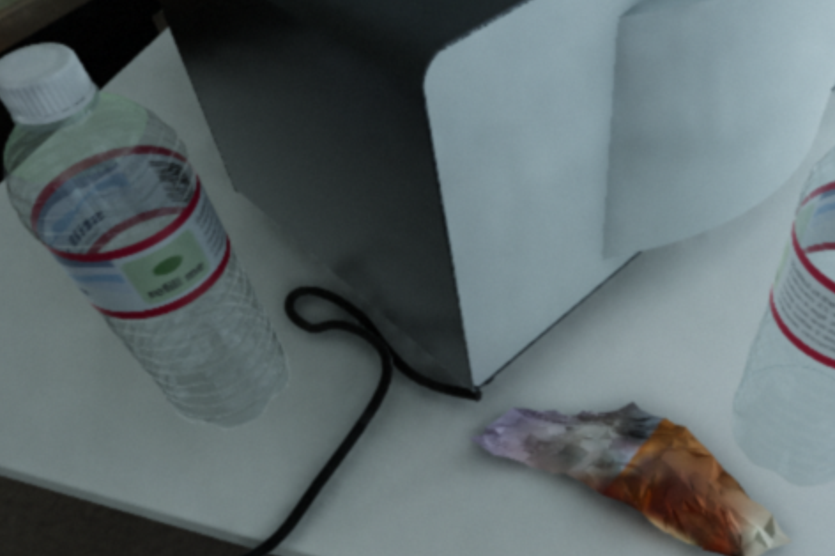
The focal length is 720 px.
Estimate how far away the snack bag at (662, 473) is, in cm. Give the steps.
Actual span ≈ 13.1 cm
Endpoints: (522, 409), (779, 527)
Span in pixels = √((779 - 522)² + (527 - 409)²) = 283 px
Distance = focal length × actual span / span in pixels = 720 × 13.1 / 283 = 33.3 cm
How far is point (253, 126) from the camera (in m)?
0.355
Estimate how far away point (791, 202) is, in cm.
45.8
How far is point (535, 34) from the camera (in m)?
0.243
